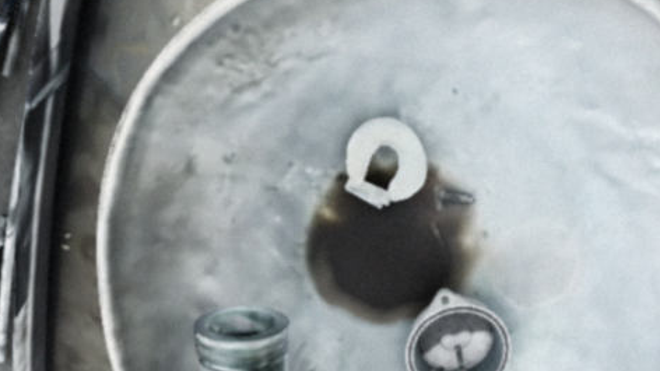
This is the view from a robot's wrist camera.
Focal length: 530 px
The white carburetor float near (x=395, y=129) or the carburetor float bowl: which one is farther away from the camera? The carburetor float bowl
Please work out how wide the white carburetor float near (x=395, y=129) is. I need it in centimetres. Around 3.8 centimetres
